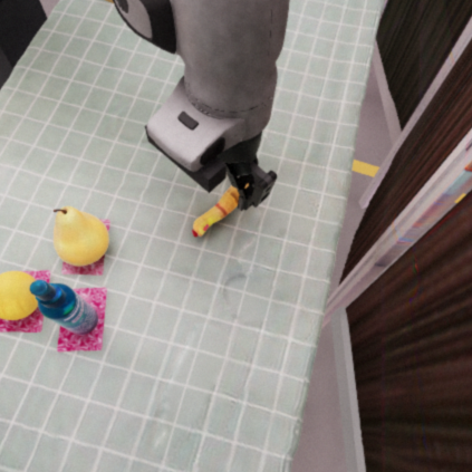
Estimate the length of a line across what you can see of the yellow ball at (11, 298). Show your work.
True span ≈ 6.1 cm
Opposite edges: (11, 271), (11, 319)
Span in pixels = 319 − 271 = 48 px
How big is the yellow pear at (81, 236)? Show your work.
True span ≈ 7.4 cm
Opposite edges: (81, 210), (81, 265)
Span in pixels = 265 − 210 = 55 px
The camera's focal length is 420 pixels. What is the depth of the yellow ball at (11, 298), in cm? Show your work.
Depth = focal length × true span / span in pixels = 420 × 6.1 / 48 = 53.4 cm
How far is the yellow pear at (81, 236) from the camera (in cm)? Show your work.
Depth = focal length × true span / span in pixels = 420 × 7.4 / 55 = 56.5 cm
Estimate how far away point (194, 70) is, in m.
0.362
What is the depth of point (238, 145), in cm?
44.1
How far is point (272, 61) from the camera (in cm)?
34.9
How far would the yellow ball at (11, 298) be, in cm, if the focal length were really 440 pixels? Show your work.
Depth = focal length × true span / span in pixels = 440 × 6.1 / 48 = 55.9 cm
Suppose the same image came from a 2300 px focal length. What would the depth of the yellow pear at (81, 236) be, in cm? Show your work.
Depth = focal length × true span / span in pixels = 2300 × 7.4 / 55 = 309.5 cm
